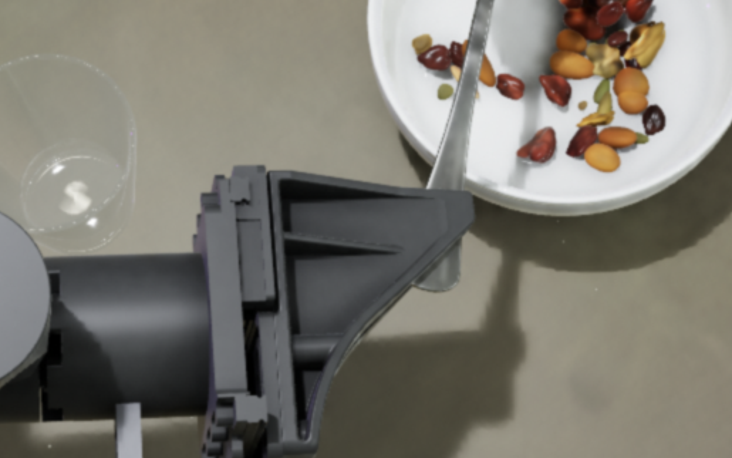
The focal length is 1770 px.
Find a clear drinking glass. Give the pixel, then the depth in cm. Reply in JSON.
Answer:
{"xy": [63, 155], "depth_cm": 77.7}

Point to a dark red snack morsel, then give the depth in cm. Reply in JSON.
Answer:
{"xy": [560, 97], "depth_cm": 77.7}

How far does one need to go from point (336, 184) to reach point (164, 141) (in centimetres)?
19.1

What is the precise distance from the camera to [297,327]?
61.3 cm

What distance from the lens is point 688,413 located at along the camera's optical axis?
75.6 cm

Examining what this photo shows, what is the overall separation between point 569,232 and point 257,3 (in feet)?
0.58

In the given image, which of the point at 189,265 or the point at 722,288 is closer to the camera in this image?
the point at 189,265

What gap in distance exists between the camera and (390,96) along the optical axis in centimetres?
72.4

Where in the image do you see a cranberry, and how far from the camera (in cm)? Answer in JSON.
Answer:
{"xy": [540, 154], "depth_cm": 76.2}

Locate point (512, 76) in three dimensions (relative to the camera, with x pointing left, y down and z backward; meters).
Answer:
(-0.065, -0.067, -0.783)

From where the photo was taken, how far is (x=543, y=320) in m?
0.77

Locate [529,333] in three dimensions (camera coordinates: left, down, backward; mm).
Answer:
(-71, 45, -768)

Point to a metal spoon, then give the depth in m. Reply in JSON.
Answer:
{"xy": [451, 162], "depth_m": 0.653}

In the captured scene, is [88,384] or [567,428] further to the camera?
[567,428]

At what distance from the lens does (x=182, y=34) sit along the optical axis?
0.81m

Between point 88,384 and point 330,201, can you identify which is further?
point 330,201

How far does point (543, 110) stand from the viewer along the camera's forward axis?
0.78 metres

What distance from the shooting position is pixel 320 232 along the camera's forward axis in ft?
2.06

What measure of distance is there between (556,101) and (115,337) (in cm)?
27.1

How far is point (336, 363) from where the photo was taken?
1.961 feet

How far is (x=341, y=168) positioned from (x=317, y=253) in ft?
0.56
